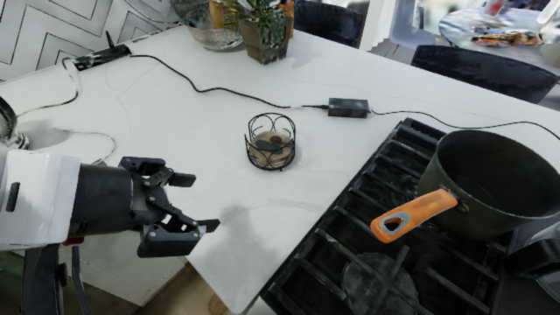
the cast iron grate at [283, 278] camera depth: 0.38 m
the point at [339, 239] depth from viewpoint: 0.46 m
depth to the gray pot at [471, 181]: 0.47 m
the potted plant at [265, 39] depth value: 0.80 m
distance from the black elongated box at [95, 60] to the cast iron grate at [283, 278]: 1.03 m
